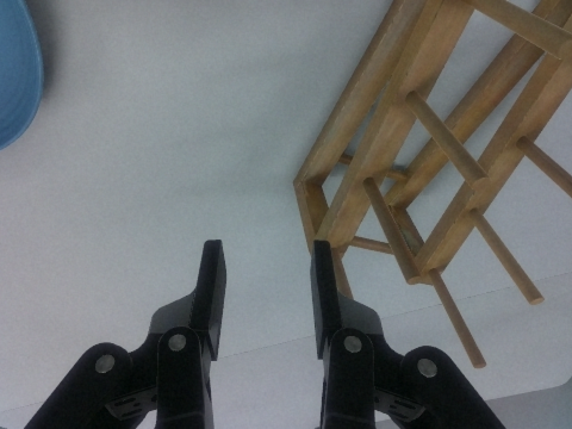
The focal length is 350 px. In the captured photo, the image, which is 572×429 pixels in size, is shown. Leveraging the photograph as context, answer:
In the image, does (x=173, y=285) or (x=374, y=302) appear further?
(x=374, y=302)

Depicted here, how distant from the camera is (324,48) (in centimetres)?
25.4

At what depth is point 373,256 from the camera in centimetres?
43.7

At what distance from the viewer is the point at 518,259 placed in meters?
0.48

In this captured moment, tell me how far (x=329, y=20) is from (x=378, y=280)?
1.101 feet

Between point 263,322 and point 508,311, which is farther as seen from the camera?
point 508,311

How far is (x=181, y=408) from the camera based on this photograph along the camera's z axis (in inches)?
3.37

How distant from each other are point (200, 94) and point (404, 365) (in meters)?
0.23

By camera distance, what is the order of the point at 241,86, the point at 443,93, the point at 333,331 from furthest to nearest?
the point at 443,93 → the point at 241,86 → the point at 333,331

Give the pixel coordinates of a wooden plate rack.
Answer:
(410,29)

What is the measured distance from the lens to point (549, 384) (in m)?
0.91

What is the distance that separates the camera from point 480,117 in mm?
294

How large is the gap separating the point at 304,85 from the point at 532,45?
0.532ft

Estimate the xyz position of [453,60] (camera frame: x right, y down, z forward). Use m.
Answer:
(0.127, -0.117, 0.273)

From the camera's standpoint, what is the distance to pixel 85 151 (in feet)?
0.94

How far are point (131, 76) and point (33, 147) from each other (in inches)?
4.23

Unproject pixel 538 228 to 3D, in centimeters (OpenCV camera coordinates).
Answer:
(30.2, 1.7, 43.6)

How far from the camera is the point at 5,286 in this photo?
39.3 centimetres
